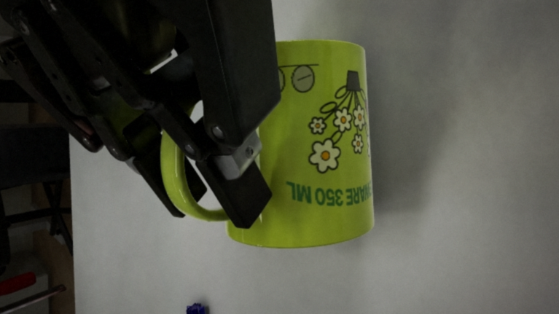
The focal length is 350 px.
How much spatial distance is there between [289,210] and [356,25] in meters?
0.126

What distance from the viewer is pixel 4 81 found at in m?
1.481

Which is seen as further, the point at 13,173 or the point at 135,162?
the point at 13,173

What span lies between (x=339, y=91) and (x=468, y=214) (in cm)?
9.8

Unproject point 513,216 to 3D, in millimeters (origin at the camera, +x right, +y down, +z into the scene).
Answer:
(116, 29, 175)

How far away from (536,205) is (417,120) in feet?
0.227

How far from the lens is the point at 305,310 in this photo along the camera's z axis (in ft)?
0.873

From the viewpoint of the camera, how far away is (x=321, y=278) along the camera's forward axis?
0.253 metres

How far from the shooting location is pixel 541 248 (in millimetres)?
169

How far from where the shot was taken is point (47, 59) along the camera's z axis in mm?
122

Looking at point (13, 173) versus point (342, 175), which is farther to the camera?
point (13, 173)

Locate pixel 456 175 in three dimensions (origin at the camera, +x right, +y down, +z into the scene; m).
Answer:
(0.095, 0.010, 0.190)

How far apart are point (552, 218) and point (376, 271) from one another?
0.327 ft

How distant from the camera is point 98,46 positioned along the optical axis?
10.2 cm

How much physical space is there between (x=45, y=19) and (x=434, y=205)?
0.198 metres

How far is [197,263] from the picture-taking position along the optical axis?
0.346 m

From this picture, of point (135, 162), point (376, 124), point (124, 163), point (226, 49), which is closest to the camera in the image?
point (226, 49)

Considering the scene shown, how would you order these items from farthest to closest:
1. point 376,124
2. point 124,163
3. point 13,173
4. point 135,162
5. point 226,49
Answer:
point 13,173
point 124,163
point 376,124
point 135,162
point 226,49

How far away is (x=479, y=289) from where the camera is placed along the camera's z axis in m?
0.188

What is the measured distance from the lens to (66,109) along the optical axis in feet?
0.518

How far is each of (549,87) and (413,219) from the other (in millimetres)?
93

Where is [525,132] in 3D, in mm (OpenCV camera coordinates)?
(117, -11, 169)

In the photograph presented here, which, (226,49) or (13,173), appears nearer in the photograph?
(226,49)
